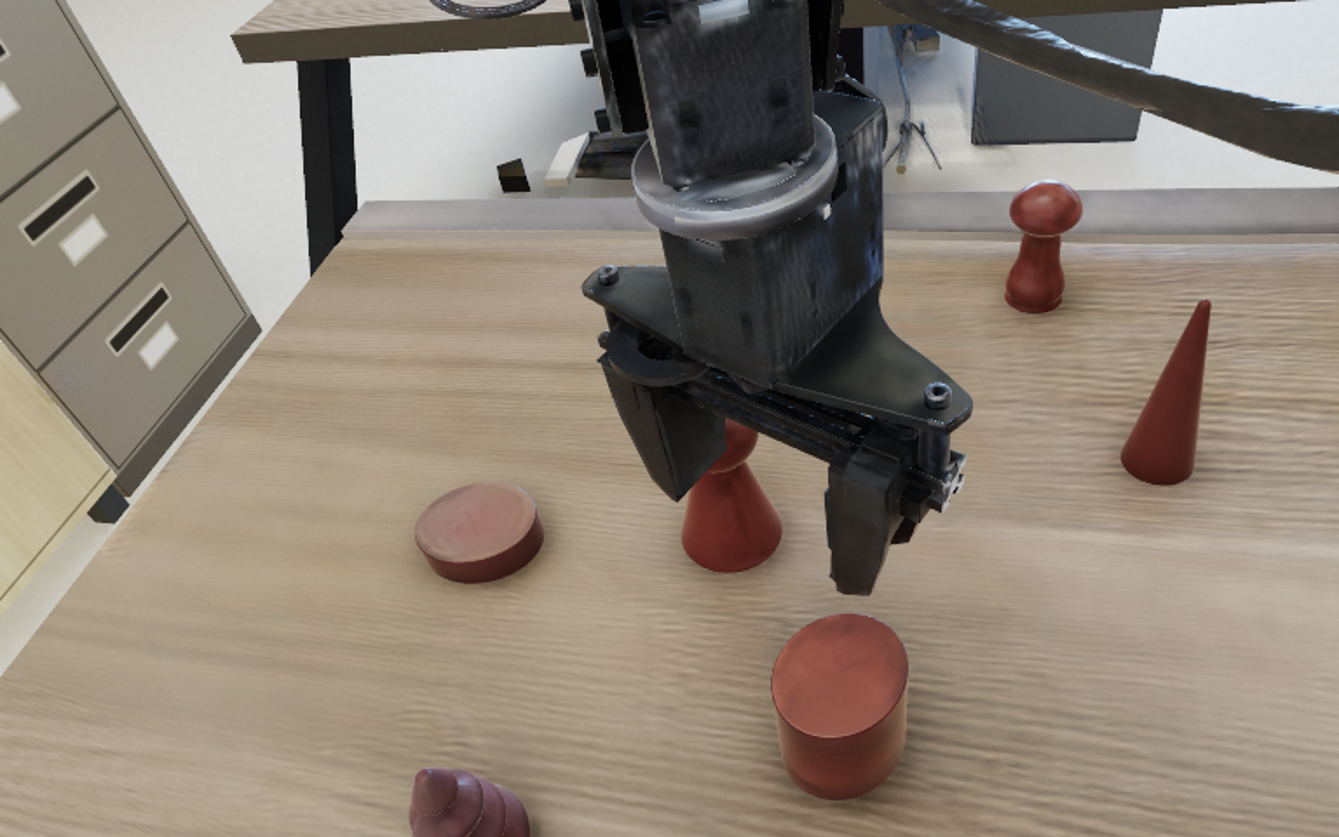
Teleop here, how wide is the red cylinder so I can set the jaws, in m?

0.037

What is the true length of the red cylinder, not its size in pixels, in m?

0.054

Can you estimate how wide the thick pinkish disc actually is, in m?

0.046

Of the two, the maroon cone near (1170, 462) and the red cylinder, which is closest to the camera?

red cylinder

